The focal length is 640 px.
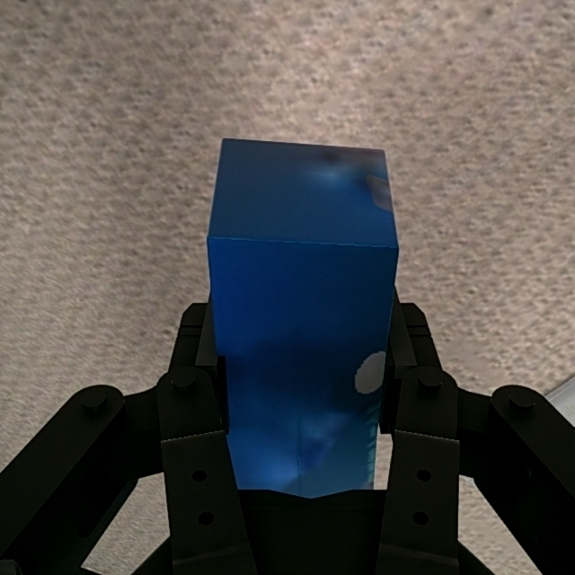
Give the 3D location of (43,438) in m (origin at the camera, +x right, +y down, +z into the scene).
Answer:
(-0.048, 0.030, 0.125)

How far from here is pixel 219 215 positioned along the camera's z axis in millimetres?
139

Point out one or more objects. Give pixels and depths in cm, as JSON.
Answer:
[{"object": "blue cookie box", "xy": [286, 391], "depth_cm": 15.3}]

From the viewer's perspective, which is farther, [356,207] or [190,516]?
[356,207]

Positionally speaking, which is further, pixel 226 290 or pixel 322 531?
pixel 226 290

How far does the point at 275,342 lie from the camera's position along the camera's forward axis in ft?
0.478

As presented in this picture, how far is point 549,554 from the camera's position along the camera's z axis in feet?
0.405

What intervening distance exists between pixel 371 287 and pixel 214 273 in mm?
34

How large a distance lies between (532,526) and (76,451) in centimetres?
9.3

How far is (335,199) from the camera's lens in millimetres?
148

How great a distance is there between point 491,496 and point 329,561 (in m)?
0.052

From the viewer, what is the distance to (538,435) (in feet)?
0.413

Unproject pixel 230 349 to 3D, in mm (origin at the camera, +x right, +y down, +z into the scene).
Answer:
(-13, 14, 147)

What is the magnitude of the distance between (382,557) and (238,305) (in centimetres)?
6.3

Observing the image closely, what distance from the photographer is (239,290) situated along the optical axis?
13.8 centimetres

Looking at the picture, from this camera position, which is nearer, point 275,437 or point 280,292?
point 280,292

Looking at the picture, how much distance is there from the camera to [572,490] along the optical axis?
11.5 centimetres

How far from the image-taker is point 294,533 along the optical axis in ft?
0.356
